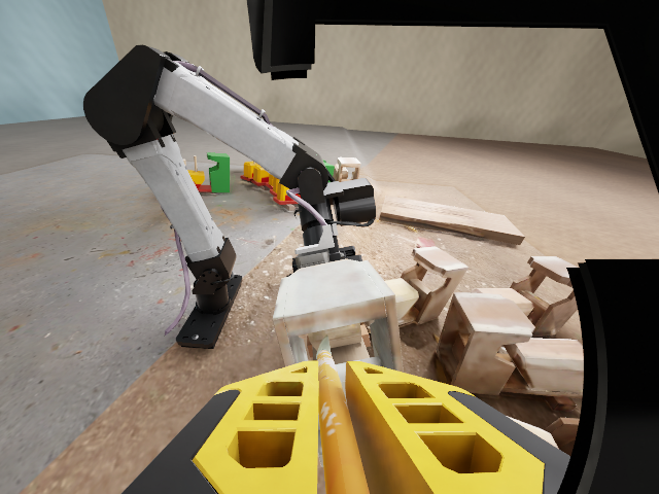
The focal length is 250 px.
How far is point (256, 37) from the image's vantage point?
1.4 cm

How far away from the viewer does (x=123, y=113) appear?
0.273 metres

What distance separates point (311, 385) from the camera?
0.066 m

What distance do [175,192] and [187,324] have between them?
0.258 metres

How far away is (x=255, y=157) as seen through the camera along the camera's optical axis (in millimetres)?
340

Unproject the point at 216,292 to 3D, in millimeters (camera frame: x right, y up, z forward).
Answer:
(-225, -89, 463)

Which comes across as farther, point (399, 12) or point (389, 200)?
point (389, 200)

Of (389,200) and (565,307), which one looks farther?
(389,200)

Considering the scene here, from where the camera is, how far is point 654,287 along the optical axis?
13 mm

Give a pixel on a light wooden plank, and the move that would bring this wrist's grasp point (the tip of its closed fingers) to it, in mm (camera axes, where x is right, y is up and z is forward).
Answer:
[505,231], offset (681, 111, 957)

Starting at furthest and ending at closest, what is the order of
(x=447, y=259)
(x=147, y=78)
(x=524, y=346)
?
(x=447, y=259)
(x=524, y=346)
(x=147, y=78)

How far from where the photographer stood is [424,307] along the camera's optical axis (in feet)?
1.997

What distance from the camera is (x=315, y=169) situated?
0.350 meters

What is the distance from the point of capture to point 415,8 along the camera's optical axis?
0.052 feet

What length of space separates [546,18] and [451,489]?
0.049 m

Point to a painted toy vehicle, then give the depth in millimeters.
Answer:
(216, 181), 1101 millimeters

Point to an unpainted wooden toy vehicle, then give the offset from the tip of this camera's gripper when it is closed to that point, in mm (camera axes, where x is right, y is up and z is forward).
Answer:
(485,325), offset (246, -80, 333)

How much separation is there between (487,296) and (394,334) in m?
0.367

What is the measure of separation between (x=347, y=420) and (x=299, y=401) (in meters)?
0.016

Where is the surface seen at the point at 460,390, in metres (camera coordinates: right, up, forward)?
(0.032, -0.036, 0.066)
